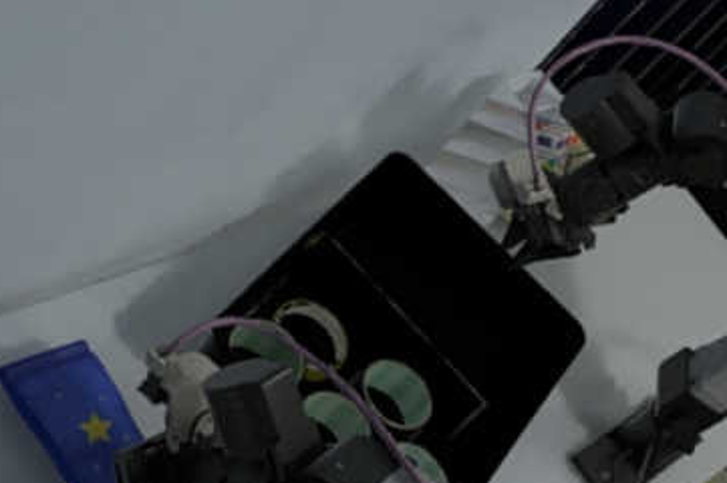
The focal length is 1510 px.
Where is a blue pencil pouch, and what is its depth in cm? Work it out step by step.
Location: (55, 409)
Endpoints: (50, 459), (127, 408)
Apparent size = sqrt((127 - 50)^2 + (459 - 408)^2) = 92 px
Actual size ≈ 8.5 cm
Depth = focal length * actual size / apparent size = 1510 * 8.5 / 92 = 139.5 cm
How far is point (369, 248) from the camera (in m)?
1.714
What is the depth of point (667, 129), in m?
1.470
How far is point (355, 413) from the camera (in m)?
1.495
